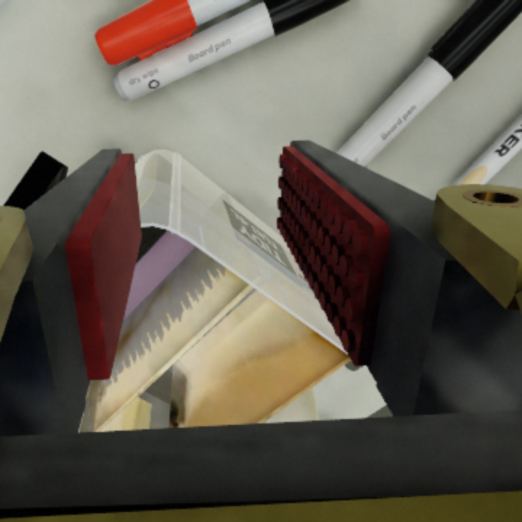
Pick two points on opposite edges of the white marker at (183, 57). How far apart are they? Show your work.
Actual size ~ 8.5 cm
Opposite edges: (116, 90), (269, 17)
Apparent size = sqrt((269 - 116)**2 + (90 - 17)**2) = 170 px
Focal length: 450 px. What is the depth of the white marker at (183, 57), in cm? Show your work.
Distance from the camera = focal length * actual size / apparent size = 450 * 8.5 / 170 = 22.5 cm
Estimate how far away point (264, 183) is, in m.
0.287
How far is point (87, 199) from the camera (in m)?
0.069
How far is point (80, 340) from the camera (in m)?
0.060
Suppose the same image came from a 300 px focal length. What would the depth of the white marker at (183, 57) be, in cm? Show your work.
Distance from the camera = focal length * actual size / apparent size = 300 * 8.5 / 170 = 15.0 cm
